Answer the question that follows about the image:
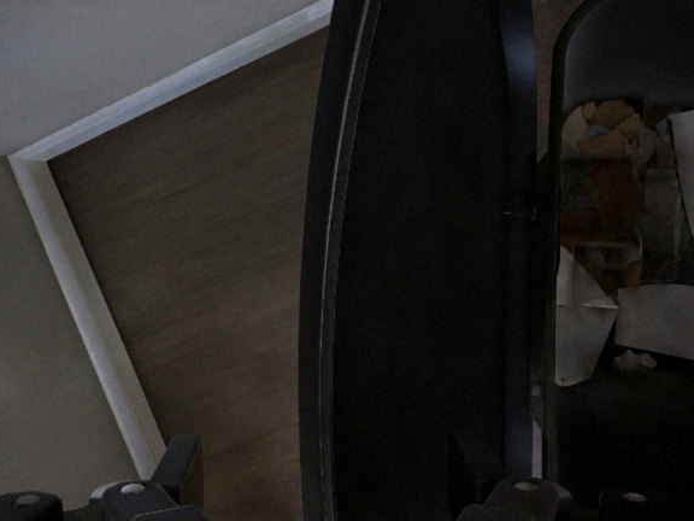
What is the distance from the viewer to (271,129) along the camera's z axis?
1.12m

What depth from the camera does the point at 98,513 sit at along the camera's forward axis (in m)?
0.15

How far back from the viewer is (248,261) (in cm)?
114.4

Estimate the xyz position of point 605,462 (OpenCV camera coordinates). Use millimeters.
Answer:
(229, 179, 705)

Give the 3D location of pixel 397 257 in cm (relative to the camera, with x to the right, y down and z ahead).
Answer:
(2.2, -0.1, 34.0)

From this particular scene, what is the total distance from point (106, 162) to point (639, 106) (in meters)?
0.75

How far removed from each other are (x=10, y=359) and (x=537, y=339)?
0.67 metres

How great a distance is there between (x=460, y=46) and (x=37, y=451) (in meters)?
0.73

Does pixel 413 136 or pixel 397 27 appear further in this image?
pixel 413 136

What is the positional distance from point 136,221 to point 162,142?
12.4 cm

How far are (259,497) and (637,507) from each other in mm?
1088

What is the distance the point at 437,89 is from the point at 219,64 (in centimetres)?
74.2

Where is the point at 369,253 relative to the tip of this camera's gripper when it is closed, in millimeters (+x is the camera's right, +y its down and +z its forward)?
(14, -56, 112)

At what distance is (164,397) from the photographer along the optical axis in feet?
3.87

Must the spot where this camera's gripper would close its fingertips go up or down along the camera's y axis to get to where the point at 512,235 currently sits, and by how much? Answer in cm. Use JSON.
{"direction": "up", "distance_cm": 7.0}

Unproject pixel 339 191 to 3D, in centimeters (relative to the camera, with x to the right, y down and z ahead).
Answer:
(-0.2, -2.1, 23.6)

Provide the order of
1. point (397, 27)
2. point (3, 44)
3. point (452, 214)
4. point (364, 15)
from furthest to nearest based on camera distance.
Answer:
point (3, 44)
point (452, 214)
point (397, 27)
point (364, 15)

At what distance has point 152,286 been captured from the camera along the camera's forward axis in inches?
46.07

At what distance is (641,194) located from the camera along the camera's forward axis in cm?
93.2

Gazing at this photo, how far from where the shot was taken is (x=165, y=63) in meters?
0.99

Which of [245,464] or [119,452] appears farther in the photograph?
[245,464]

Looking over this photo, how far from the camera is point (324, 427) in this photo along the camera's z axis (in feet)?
0.77

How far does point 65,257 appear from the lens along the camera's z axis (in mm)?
1114

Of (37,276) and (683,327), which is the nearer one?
(683,327)

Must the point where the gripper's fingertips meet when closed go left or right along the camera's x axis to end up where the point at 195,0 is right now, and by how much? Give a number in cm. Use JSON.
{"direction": "left", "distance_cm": 15.7}

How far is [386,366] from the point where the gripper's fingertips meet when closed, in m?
0.14

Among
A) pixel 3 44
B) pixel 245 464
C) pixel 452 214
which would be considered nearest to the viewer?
pixel 452 214
